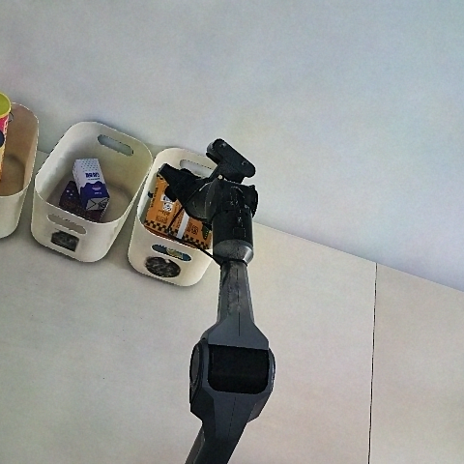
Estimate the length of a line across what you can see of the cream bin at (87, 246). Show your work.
Physical size: about 27.1 cm
Opposite edges: (55, 250), (113, 128)
Size in the image = sqrt((113 - 55)^2 + (250 - 128)^2) = 135 px
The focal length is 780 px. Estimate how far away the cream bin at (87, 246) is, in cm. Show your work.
Depth = focal length * physical size / size in the image = 780 * 27.1 / 135 = 156.6 cm
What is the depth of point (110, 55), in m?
1.454
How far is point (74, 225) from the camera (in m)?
1.566
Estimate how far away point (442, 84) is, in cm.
140.6
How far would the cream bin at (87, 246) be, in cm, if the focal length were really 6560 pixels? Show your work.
Depth = focal length * physical size / size in the image = 6560 * 27.1 / 135 = 1316.9 cm
